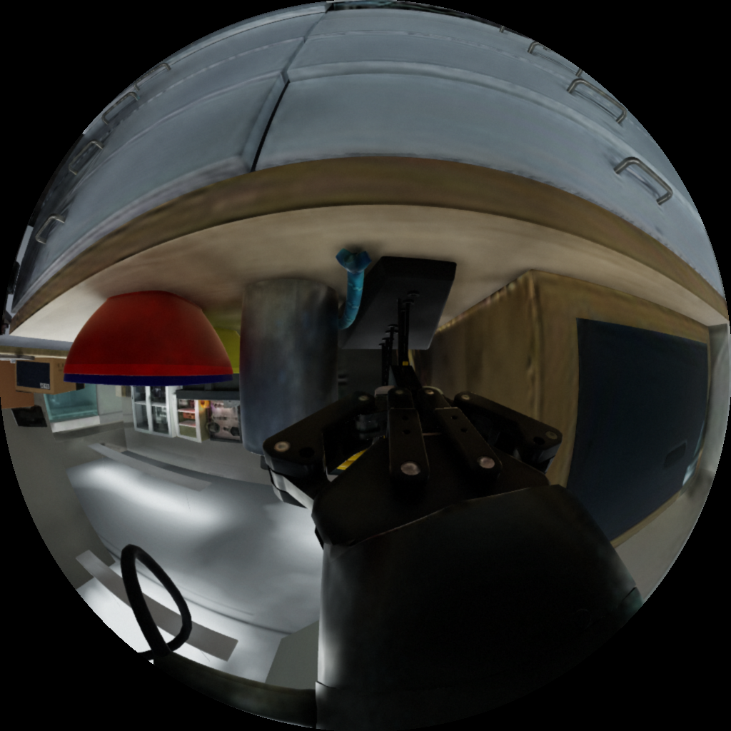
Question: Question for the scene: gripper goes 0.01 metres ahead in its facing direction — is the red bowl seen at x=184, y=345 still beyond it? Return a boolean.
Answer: true

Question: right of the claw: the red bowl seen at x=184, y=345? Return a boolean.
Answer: false

